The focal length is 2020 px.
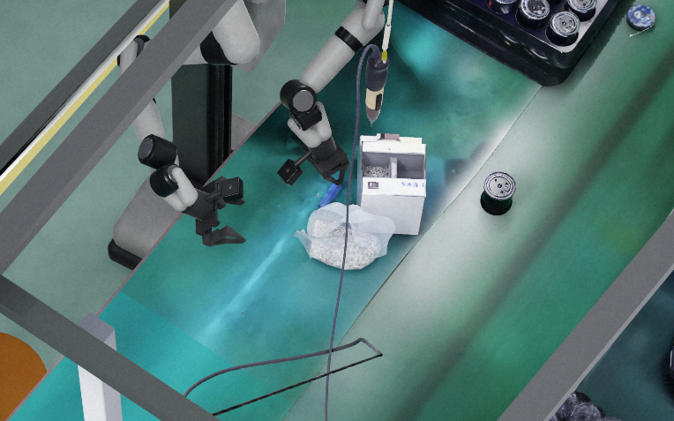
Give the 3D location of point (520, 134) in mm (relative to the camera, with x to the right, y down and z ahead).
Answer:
(417, -172, 4582)

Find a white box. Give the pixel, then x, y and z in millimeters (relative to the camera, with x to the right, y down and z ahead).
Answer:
(381, 199), at (95, -24, 4297)

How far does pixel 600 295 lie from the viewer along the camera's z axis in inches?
172.44

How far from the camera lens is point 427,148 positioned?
4.544 meters

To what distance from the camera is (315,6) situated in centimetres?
565.8

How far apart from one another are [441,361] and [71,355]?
152.5 centimetres

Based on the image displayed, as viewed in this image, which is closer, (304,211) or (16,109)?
(304,211)

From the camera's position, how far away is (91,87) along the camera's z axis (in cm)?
547.7

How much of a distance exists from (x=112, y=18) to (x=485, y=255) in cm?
164.1

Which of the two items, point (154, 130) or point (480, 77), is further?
point (480, 77)

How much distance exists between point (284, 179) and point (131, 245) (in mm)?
821

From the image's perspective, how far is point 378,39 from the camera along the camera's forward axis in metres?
4.691

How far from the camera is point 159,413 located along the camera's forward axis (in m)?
2.838

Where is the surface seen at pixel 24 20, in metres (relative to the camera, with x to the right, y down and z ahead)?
(-0.864, -0.524, 5.579)

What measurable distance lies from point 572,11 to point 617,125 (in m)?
0.281

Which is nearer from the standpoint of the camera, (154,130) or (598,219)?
(154,130)

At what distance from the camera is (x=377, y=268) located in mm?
4379

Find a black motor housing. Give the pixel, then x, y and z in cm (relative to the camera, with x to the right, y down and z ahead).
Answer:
[494,196], at (34.4, -3.1, 441.2)

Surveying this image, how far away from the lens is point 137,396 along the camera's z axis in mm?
2843
